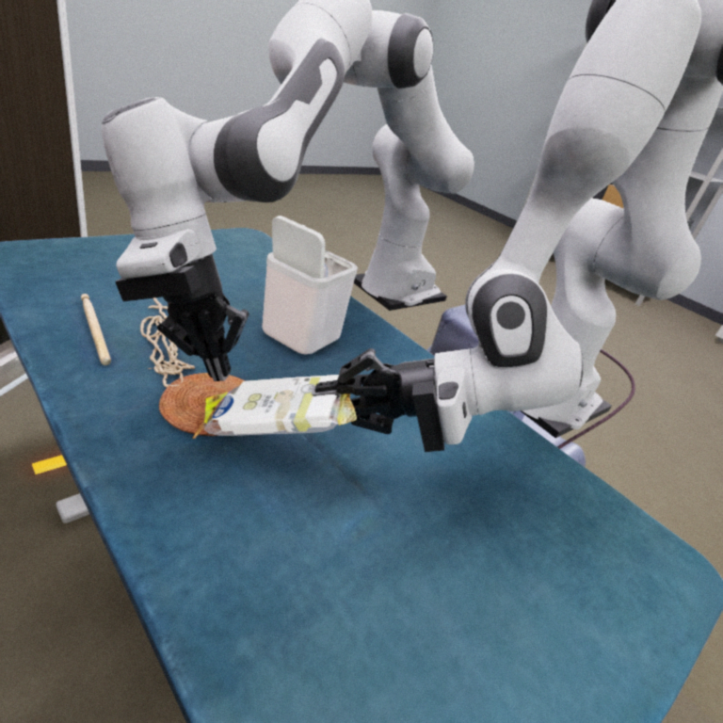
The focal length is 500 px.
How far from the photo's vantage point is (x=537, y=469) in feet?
2.777

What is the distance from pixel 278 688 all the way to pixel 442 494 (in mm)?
354

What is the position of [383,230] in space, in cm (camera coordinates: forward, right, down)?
(120.8, 5.3, -31.7)

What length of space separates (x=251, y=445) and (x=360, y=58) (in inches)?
25.05

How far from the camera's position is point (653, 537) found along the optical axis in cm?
77.0

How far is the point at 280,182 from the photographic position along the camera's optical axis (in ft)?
1.886

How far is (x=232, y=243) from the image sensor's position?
4.520 feet

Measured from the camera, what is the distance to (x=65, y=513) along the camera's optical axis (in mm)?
1367

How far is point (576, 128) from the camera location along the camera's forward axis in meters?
0.535

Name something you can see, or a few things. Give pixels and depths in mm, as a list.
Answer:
- light wooden stick (100, 347): 850 mm
- beige twisted rope (178, 369): 869 mm
- white bin (296, 295): 926 mm

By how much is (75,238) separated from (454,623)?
46.38 inches

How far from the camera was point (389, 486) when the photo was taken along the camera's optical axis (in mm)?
744

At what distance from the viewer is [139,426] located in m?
0.740

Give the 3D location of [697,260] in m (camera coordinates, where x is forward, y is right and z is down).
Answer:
(0.744, 0.500, -0.151)

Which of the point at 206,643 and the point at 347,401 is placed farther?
the point at 347,401

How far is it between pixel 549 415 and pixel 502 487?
0.228 m

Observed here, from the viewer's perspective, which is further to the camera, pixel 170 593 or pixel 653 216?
pixel 653 216

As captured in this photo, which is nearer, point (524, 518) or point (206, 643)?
point (206, 643)
